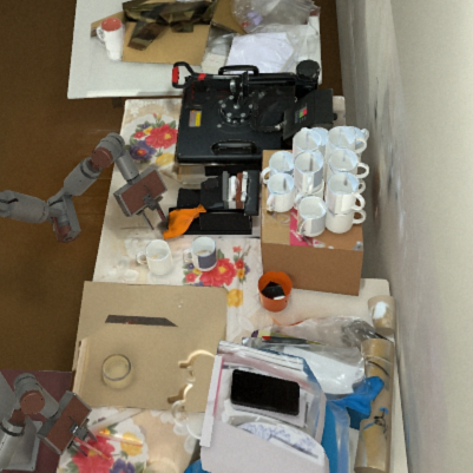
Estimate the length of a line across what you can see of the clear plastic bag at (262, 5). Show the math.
True span ≈ 34.1 cm
Edges: (230, 2), (313, 10)
Apparent span = √((313 - 230)² + (10 - 2)²) = 83 px
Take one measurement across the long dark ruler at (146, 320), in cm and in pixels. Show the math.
True span ≈ 21.1 cm
Edges: (106, 318), (171, 322)
Apparent span = √((171 - 106)² + (322 - 318)²) = 65 px
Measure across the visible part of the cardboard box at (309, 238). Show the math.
True span ≈ 29.2 cm
Edges: (260, 233), (363, 245)
Apparent span = √((363 - 260)² + (245 - 233)²) = 104 px
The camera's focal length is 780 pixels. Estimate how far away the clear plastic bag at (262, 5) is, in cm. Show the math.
Depth = focal length · true span / apparent span = 780 · 34.1 / 83 = 320.5 cm
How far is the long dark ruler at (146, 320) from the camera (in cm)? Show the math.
Depth = focal length · true span / apparent span = 780 · 21.1 / 65 = 253.2 cm
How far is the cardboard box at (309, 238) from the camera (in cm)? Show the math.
Depth = focal length · true span / apparent span = 780 · 29.2 / 104 = 219.0 cm
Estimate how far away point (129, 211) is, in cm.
239.7
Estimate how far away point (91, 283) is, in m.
2.584
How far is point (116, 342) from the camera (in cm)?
244.3
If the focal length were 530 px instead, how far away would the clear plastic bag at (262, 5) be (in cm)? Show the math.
Depth = focal length · true span / apparent span = 530 · 34.1 / 83 = 217.7 cm
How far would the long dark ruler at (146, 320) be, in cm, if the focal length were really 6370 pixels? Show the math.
Depth = focal length · true span / apparent span = 6370 · 21.1 / 65 = 2067.8 cm
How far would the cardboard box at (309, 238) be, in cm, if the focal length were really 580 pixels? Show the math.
Depth = focal length · true span / apparent span = 580 · 29.2 / 104 = 162.8 cm
